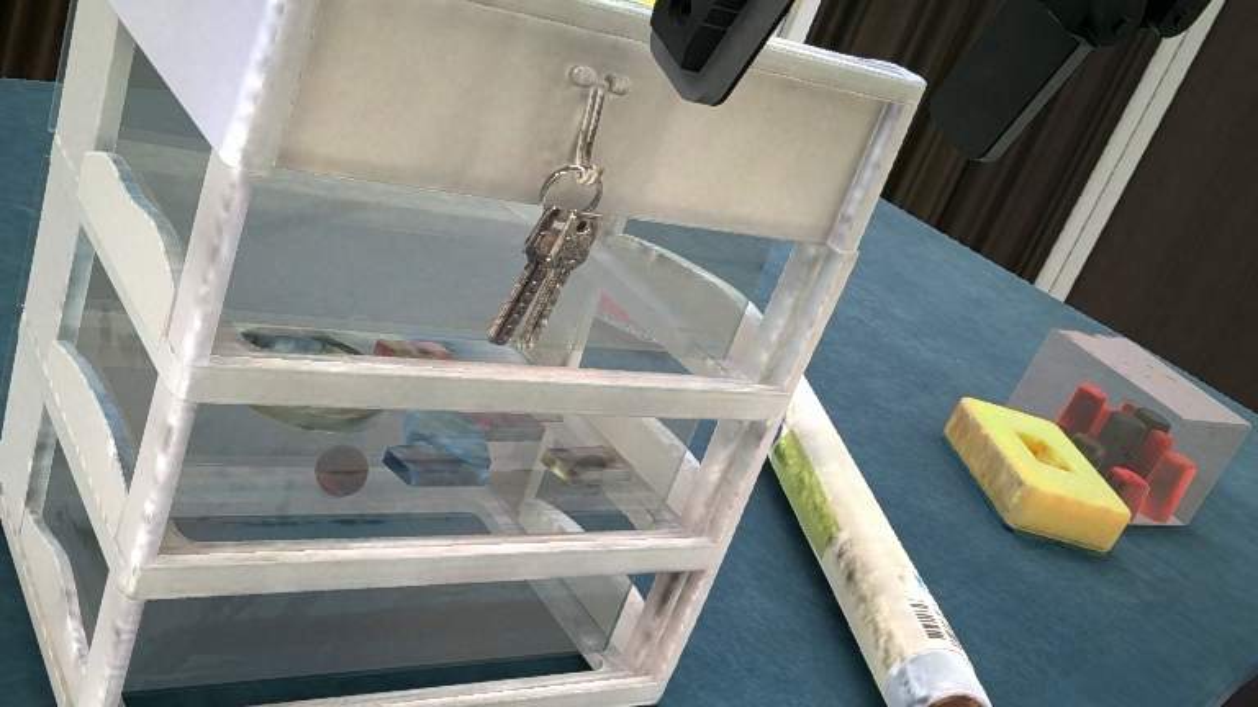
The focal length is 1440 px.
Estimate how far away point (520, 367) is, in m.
0.43
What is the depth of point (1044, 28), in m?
0.33
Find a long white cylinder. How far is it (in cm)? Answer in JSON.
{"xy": [924, 652], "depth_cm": 56.9}
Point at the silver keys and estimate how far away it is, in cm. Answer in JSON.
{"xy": [543, 257], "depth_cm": 39.6}
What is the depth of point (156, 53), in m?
0.38
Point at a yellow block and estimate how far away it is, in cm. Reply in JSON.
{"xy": [1050, 498], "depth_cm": 78.7}
